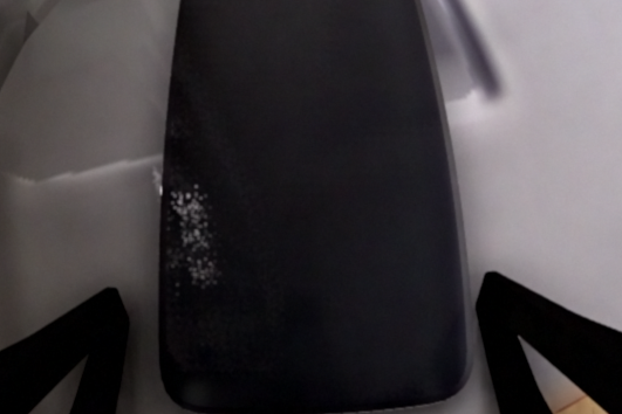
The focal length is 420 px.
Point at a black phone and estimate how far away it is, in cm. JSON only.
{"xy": [257, 287], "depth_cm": 10.4}
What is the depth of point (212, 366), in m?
0.10
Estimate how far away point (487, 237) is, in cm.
11.7
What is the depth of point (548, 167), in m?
0.12
